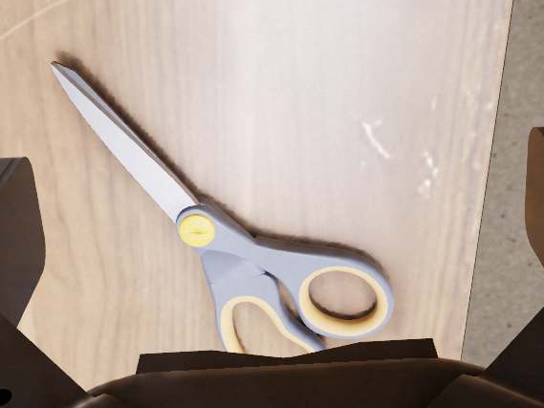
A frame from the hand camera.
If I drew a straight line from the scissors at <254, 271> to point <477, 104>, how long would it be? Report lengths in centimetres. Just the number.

12.8

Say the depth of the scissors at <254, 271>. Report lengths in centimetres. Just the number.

40.6

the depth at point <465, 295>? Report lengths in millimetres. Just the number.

427

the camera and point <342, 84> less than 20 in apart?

yes

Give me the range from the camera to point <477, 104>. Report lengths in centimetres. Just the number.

38.1

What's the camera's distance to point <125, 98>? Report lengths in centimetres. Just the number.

38.1

